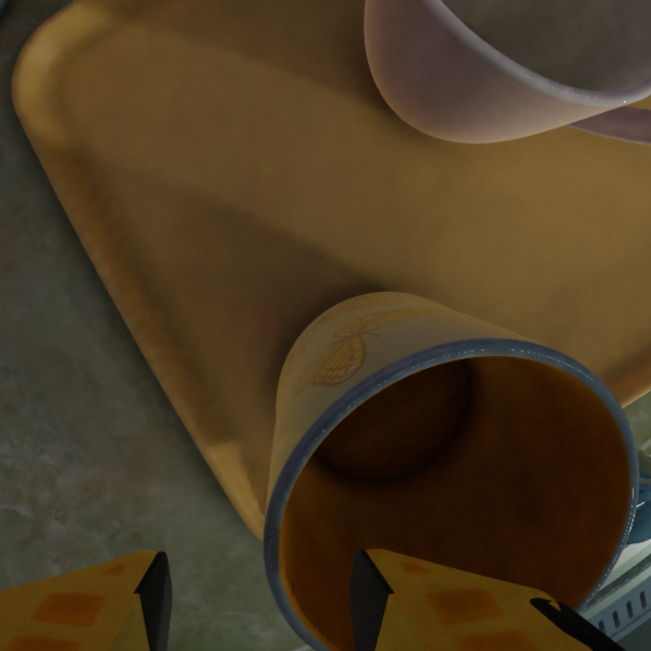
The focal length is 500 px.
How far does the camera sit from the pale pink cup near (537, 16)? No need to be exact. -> 15 cm
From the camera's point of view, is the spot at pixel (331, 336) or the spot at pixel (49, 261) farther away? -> The spot at pixel (49, 261)
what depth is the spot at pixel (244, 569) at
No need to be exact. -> 22 cm
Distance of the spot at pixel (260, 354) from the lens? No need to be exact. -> 20 cm
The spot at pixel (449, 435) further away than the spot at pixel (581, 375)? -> Yes
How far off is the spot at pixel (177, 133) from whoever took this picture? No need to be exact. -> 19 cm
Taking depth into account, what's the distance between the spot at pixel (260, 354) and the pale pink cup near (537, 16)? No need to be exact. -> 17 cm
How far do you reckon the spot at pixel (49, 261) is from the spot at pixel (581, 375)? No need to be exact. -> 20 cm
